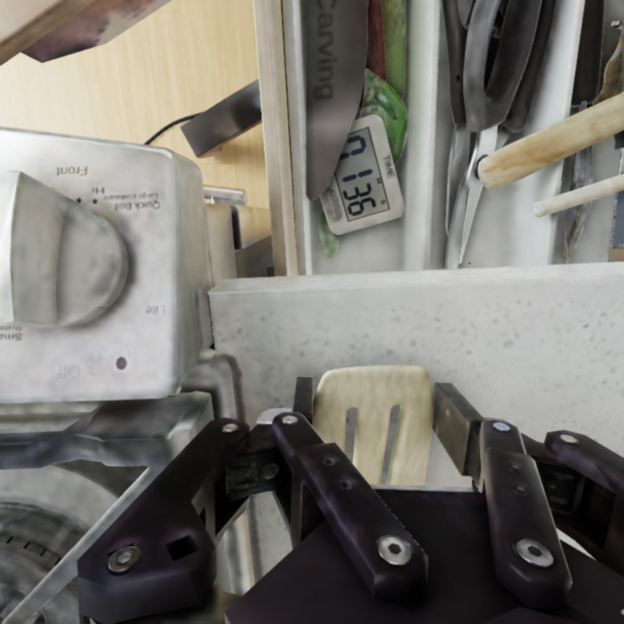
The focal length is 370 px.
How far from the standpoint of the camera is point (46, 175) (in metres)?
0.160

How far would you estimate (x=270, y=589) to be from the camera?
0.219 ft

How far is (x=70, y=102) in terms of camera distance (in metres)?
0.963

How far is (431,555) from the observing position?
2.88 inches

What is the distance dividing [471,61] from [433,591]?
0.954 ft

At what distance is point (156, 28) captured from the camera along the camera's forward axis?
0.918 metres

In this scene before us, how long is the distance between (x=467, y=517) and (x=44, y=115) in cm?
128.7

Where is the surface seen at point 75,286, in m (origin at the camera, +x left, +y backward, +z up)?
(0.091, -0.142, 0.010)

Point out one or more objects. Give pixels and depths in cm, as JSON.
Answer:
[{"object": "kitchen shears", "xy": [528, 42], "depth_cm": 24.6}, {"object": "green utensil", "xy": [391, 29], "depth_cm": 27.3}, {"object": "dark grey blade", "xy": [340, 94], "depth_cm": 27.2}, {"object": "digital timer", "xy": [361, 173], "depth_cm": 28.6}, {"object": "wooden utensil", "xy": [501, 170], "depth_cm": 25.7}]

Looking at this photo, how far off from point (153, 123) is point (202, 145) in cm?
22.8

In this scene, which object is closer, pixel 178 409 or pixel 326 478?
pixel 326 478

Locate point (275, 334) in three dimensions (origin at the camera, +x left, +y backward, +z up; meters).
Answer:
(0.018, -0.179, -0.011)

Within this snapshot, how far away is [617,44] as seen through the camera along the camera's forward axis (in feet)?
0.919

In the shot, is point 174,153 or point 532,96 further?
point 532,96

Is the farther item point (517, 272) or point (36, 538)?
point (36, 538)

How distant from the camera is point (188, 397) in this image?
0.170 m

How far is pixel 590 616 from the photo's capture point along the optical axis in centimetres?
6.3

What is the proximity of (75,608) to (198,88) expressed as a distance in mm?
1064
